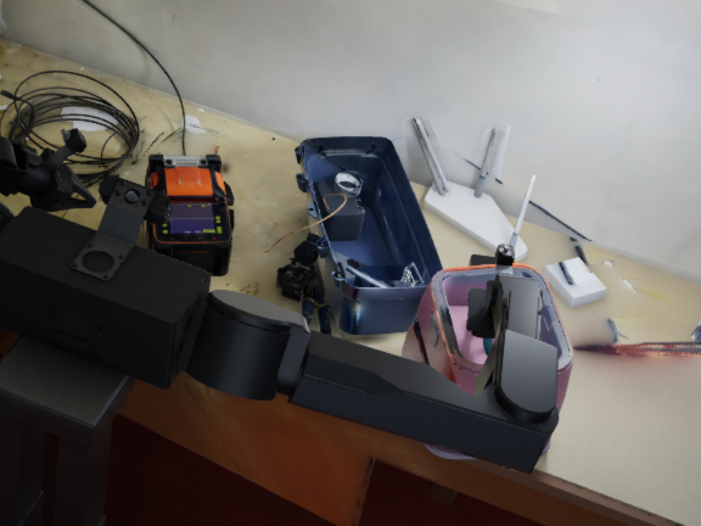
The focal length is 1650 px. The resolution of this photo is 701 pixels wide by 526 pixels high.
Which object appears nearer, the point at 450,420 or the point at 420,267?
the point at 450,420

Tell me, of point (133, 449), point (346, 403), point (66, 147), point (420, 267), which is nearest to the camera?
point (346, 403)

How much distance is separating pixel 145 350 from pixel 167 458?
1.464 m

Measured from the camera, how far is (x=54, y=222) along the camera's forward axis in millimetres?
2105

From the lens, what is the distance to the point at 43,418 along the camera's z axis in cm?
203.6

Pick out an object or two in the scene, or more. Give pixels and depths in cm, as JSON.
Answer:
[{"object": "white slab", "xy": [477, 214], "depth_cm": 302.6}, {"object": "white box", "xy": [571, 278], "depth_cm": 292.4}]

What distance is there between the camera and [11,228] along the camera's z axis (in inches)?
82.03

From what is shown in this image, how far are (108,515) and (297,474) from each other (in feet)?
2.266

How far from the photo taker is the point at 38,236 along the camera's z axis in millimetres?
2080

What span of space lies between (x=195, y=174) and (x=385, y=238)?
36.6 cm

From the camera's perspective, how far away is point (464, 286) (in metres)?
2.648

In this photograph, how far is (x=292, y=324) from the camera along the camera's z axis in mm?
2036

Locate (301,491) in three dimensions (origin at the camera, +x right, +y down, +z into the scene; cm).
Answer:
(-8.4, 39.0, 281.6)

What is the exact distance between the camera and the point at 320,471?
276.9 centimetres

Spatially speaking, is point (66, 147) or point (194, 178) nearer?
point (66, 147)

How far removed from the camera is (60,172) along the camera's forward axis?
2.528 m

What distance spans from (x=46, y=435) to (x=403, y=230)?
1.034 meters

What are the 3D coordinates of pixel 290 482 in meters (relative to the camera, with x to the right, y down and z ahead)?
(-0.103, 0.375, 2.813)
